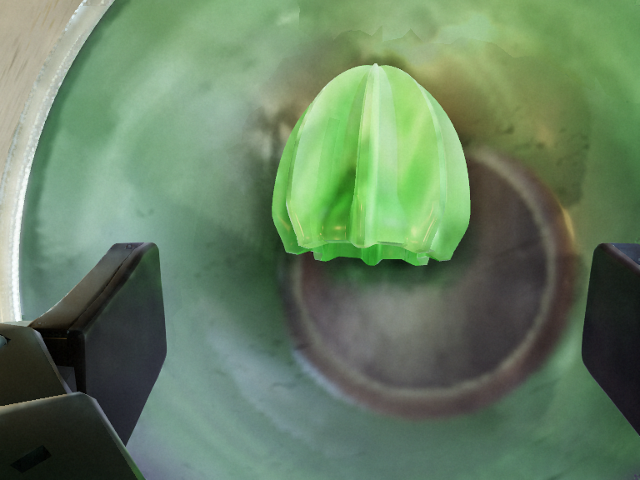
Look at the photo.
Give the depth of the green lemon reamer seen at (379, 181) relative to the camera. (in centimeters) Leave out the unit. 19.1
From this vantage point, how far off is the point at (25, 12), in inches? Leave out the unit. 11.2
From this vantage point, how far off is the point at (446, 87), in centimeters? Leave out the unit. 22.8
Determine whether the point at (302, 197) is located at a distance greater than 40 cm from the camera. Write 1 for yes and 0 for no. 0
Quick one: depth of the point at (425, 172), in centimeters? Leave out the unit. 18.5
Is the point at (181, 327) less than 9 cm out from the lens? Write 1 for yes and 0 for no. 0
